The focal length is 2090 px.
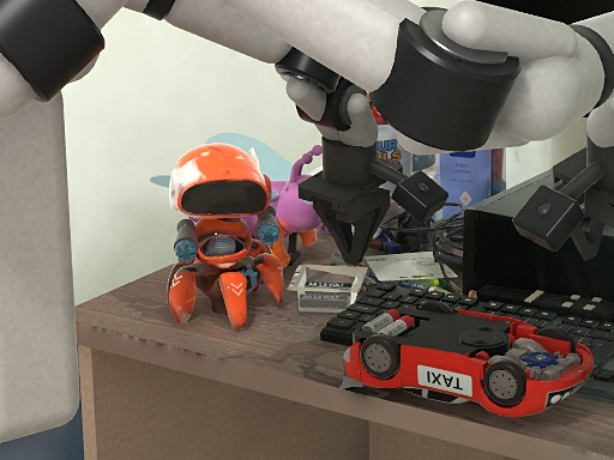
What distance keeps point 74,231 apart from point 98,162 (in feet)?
0.30

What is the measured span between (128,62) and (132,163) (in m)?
0.12

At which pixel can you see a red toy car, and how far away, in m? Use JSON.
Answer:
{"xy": [452, 344], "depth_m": 1.882}

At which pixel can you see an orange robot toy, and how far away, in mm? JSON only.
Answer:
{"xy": [218, 183], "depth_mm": 2055}

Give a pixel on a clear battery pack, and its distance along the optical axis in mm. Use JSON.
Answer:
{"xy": [311, 296], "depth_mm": 2131}

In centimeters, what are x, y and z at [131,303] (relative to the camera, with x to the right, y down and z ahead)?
(-18.3, 7.7, 217.5)

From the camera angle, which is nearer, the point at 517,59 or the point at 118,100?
the point at 517,59

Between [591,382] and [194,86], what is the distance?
2.596 ft

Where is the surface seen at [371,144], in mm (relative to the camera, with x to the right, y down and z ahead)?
(65, -87, 2118)

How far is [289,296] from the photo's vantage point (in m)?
2.19

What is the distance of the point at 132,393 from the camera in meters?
2.24

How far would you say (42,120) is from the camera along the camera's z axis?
1.58 meters

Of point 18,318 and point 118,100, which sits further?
point 118,100

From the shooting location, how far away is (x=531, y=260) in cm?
208.9

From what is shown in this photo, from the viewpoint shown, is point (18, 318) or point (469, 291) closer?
point (18, 318)

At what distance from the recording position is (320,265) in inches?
86.34

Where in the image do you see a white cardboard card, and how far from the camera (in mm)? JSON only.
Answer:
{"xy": [421, 265], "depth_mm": 2232}

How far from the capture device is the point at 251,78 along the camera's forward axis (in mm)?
2535

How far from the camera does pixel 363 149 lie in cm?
211.6

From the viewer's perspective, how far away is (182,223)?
2.10m

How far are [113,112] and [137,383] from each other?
41.0cm
